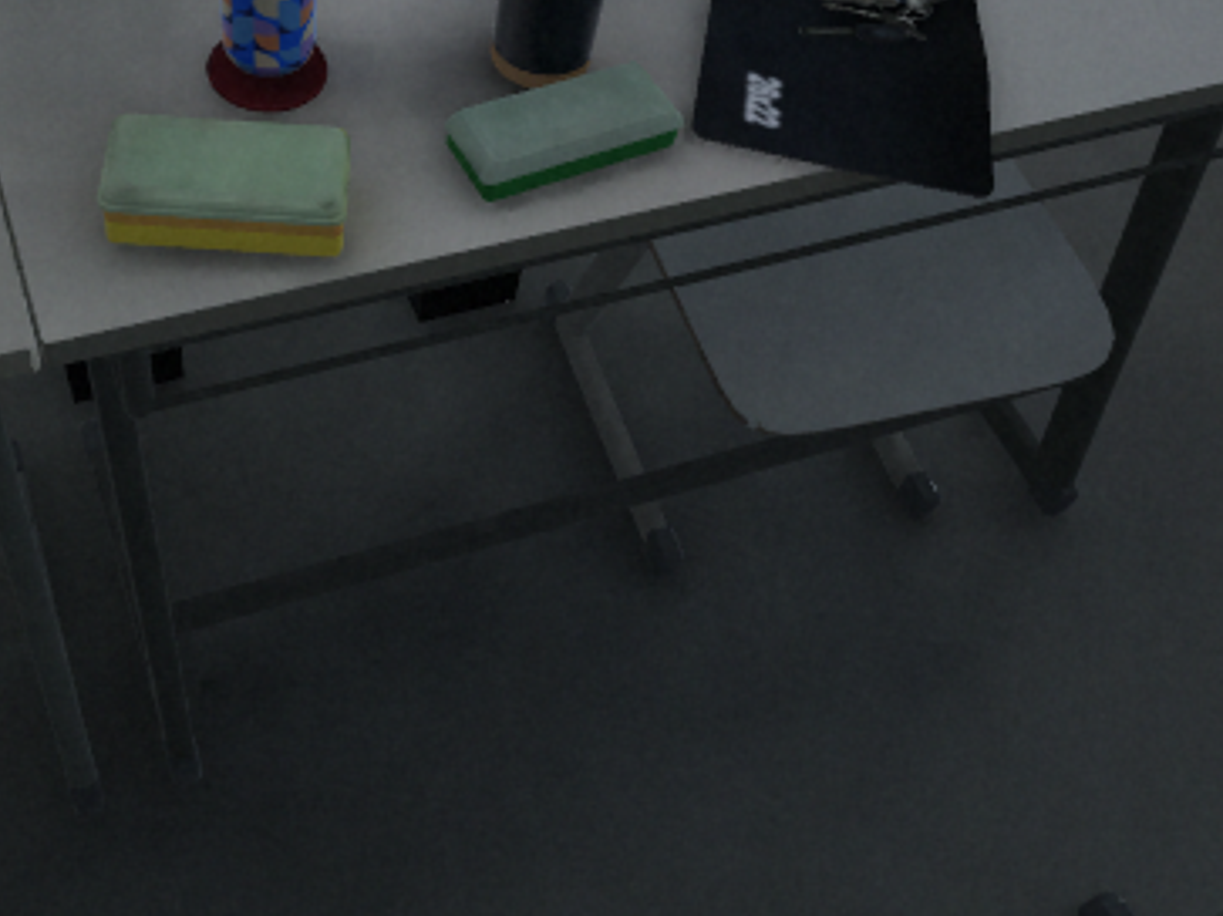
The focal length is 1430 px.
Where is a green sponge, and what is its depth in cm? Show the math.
Position in the image: (601, 116)
Edges: (458, 161), (666, 97)
Size in the image = sqrt((666 - 458)**2 + (161 - 97)**2) = 218 px
Actual size ~ 15.9 cm
Depth = focal length * actual size / size in the image = 1430 * 15.9 / 218 = 104.3 cm
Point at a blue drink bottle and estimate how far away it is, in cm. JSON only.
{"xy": [284, 15], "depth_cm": 99.7}
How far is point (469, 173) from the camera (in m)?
1.012
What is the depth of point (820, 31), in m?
1.128
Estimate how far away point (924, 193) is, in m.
1.538
